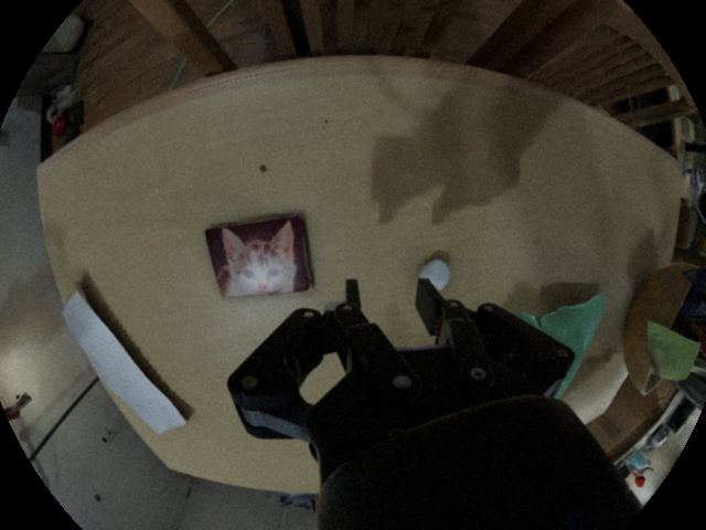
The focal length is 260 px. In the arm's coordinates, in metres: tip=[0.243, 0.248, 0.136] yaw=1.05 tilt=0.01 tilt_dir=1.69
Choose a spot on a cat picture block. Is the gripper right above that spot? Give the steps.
Cat picture block: pixel (265, 257)
Where the gripper would land: (372, 256)
Error right in the picture ≈ -0.101 m
Error up in the picture ≈ 0.001 m
Picture right, in the arm's axes = (cos(yaw), sin(yaw)) = (cos(1.05), sin(1.05)) = (0.498, 0.867)
Picture up, in the arm's axes = (-sin(yaw), cos(yaw)) = (-0.867, 0.498)
Move = error right * picture right + error up * picture up = -0.101 * (0.498, 0.867) + 0.001 * (-0.867, 0.498) = (-0.051, -0.087) m
Goal = tip + move = (0.243, 0.248) + (-0.051, -0.087) = (0.192, 0.161) m
Length of the move = sqrt((-0.051)^2 + (-0.087)^2) = 0.101 m
Lined up (within 0.02 m)? 0.101 >= 0.02, so no
